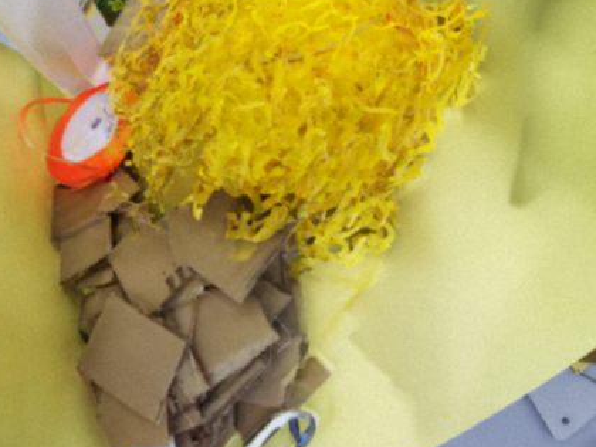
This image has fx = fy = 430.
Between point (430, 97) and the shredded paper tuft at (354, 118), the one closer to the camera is point (430, 97).
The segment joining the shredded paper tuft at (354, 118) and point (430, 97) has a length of 4.5 centimetres.
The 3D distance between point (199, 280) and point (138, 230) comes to 5.0 centimetres.
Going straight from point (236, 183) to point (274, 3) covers 11.4 centimetres.
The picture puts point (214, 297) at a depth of 23.1 centimetres.
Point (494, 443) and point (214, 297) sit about 92.5 centimetres from each other.
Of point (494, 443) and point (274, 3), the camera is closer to point (274, 3).
